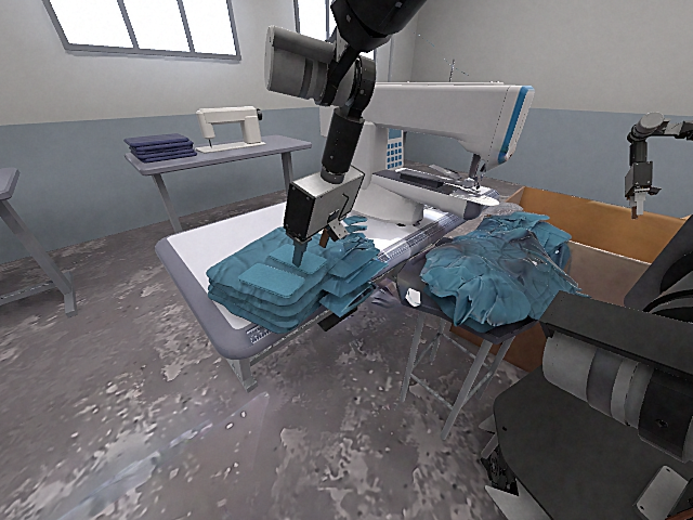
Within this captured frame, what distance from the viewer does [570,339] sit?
0.832ft

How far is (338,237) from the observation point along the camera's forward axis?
43.8 cm

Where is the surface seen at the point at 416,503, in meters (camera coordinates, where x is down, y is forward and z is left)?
(0.793, 0.847, -0.228)

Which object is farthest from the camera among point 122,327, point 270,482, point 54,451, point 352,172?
point 122,327

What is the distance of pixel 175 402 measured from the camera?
1.11 metres

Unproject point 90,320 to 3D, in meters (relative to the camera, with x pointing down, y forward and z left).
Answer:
(0.347, 1.496, 1.477)

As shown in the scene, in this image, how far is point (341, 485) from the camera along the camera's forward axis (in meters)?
0.88

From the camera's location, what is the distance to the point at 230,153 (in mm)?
1786

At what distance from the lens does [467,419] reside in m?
1.06

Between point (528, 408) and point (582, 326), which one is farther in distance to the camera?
point (528, 408)

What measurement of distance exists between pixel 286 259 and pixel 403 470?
0.90m

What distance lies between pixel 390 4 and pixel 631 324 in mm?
306

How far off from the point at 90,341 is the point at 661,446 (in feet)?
6.57

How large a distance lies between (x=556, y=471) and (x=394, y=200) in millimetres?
836

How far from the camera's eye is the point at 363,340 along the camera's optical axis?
1383 millimetres

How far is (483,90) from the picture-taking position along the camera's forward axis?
21.84 inches
